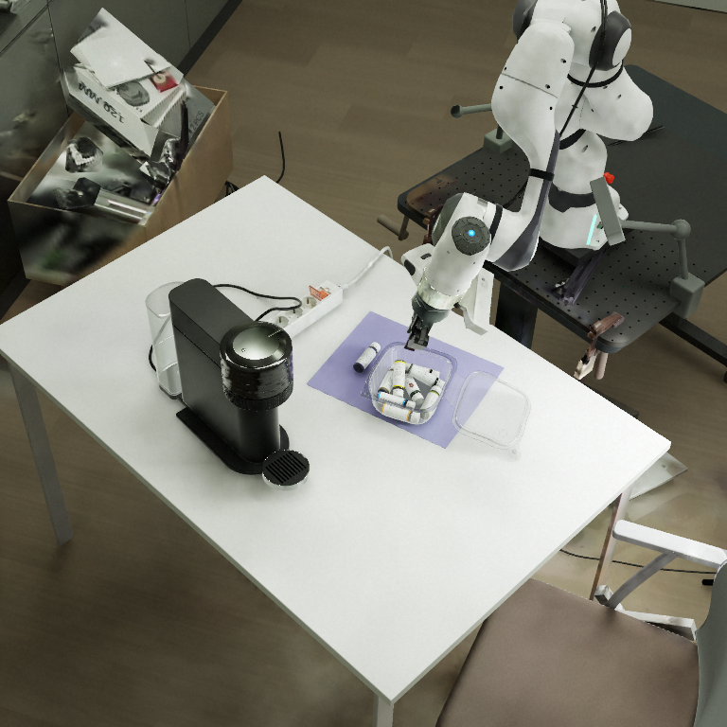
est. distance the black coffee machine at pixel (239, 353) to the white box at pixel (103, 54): 5.6 feet
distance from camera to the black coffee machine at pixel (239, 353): 6.9 feet
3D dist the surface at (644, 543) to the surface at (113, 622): 4.4 feet
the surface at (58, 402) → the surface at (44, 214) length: 3.2 feet
